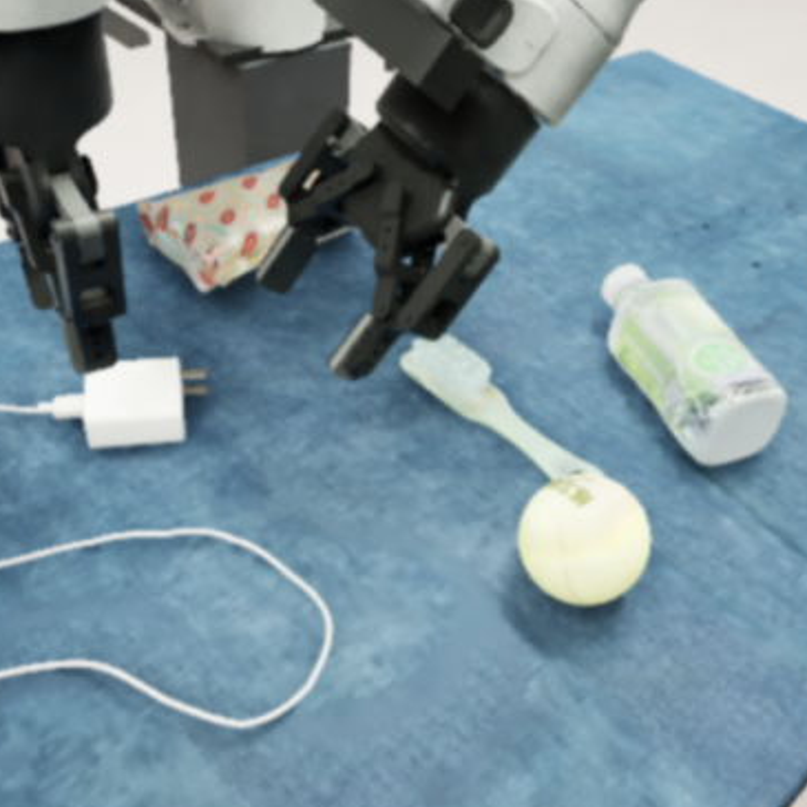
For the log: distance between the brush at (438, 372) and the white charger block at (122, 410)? approx 0.187 m
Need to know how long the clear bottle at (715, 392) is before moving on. close to 0.132 m
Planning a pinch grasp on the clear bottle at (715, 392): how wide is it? Approximately 0.064 m.
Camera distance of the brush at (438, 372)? Roughly 0.566 m from the viewpoint.
